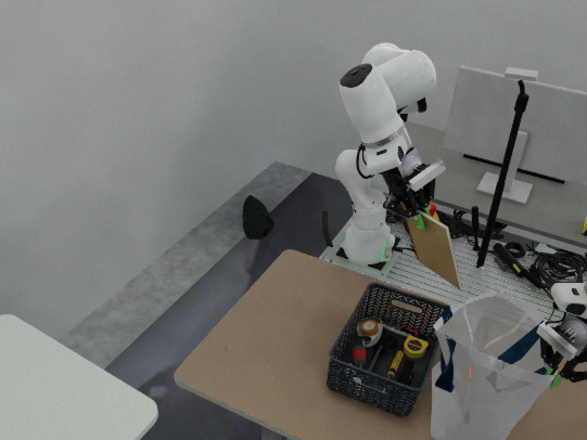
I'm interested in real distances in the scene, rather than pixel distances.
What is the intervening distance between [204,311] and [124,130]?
3.089ft

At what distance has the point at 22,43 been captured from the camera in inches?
80.67

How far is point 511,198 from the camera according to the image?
2186 millimetres

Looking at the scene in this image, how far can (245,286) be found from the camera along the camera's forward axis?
2997 millimetres

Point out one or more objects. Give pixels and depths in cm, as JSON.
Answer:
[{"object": "brown spiral notebook", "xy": [424, 241], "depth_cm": 127.8}, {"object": "tape dispenser", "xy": [373, 331], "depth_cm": 149.1}, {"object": "grey plastic basket", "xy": [342, 384], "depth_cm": 138.4}, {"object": "white shopping bag", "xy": [480, 380], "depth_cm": 111.7}]

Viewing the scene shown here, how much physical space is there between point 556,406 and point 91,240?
6.786 ft

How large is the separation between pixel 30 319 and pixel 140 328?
1.598ft

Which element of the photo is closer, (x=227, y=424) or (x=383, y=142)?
(x=383, y=142)

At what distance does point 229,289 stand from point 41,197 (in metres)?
1.04

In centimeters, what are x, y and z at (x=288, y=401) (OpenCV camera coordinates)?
(-1.3, 43.5, 134.0)

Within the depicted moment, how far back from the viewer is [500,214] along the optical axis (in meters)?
2.12

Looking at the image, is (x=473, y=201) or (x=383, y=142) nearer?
(x=383, y=142)

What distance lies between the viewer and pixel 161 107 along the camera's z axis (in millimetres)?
2817

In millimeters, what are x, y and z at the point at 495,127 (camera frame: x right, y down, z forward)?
(755, -345, 2144)

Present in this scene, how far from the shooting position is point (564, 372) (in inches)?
42.25

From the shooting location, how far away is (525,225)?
2.06 metres

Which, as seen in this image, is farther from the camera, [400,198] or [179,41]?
[179,41]

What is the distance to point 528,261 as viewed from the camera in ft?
6.62
